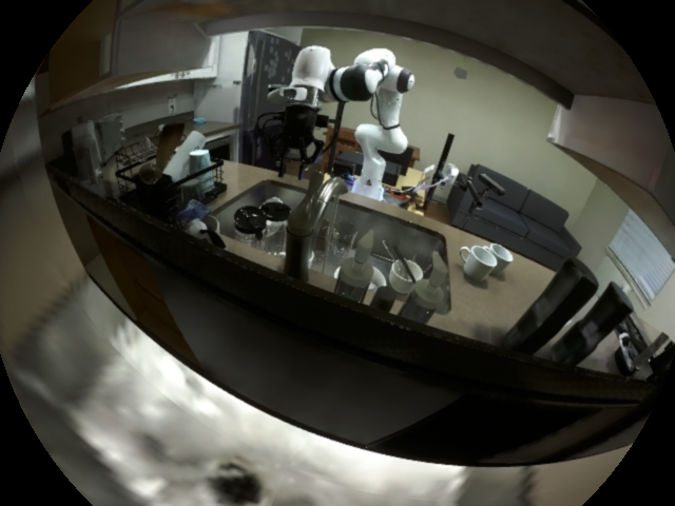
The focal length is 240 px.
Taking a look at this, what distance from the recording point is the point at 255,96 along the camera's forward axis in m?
1.725

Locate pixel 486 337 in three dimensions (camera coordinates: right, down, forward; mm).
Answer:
(349, 198, 469)

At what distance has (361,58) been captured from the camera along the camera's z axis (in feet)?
1.937

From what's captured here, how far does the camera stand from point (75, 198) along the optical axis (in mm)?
579

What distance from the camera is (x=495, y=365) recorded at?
0.327 metres

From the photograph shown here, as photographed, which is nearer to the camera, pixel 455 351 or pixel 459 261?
pixel 455 351

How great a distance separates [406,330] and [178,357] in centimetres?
135.7

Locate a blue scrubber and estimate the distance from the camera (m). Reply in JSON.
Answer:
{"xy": [194, 206], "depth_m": 0.553}

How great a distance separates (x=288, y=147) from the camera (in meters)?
0.525

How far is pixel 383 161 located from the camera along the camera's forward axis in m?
1.104

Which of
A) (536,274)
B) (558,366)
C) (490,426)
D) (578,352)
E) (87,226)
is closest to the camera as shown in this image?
(558,366)

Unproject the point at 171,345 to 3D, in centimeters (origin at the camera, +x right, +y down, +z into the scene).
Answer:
(-90.4, 50.2, 103.9)

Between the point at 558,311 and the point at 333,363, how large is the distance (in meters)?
0.472

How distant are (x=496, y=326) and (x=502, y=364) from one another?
0.214 metres

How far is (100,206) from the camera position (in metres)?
0.491

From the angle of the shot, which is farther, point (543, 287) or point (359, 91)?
point (543, 287)

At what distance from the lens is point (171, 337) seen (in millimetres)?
1071

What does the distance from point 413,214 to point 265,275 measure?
2.227ft

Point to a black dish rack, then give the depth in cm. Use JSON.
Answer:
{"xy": [219, 186], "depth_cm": 77.2}
